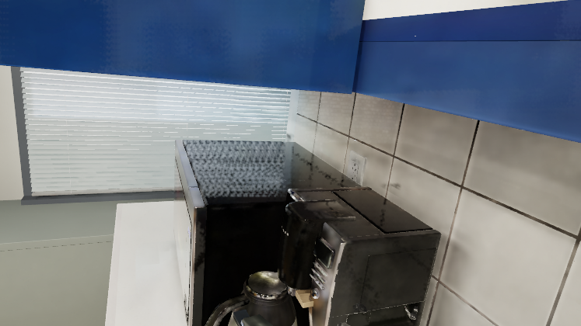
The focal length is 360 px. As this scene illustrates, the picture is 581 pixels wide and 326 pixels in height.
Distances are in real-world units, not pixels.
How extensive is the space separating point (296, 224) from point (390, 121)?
423 millimetres

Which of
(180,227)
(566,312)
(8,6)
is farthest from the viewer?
(180,227)

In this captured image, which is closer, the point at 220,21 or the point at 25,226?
the point at 220,21

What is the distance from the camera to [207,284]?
69.8cm

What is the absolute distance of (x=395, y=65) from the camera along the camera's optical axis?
0.331 meters

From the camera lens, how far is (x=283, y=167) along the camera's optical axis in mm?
931

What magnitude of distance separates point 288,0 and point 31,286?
1.531 m

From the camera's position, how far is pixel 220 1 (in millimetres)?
336

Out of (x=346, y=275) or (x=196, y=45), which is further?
(x=346, y=275)

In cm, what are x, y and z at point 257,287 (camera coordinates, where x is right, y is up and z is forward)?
(-5.7, -21.9, 63.6)

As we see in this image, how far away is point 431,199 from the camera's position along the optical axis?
748mm

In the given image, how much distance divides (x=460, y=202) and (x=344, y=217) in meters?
0.251

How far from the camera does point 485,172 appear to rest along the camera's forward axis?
24.88 inches

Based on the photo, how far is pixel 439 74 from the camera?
0.933 ft

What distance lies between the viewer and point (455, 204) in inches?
27.24

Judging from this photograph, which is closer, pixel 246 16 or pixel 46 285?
pixel 246 16

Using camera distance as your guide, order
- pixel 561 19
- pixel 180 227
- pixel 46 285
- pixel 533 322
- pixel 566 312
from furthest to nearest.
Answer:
pixel 46 285 > pixel 180 227 > pixel 533 322 > pixel 566 312 > pixel 561 19

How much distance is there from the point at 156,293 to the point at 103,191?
96.7 cm

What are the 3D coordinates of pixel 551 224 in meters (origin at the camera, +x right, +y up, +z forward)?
(0.383, -0.091, 0.536)

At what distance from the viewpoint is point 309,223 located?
1.846ft

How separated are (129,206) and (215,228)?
0.853 metres

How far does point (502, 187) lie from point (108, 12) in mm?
613

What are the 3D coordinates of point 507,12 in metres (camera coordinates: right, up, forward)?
(0.138, 0.096, 0.231)
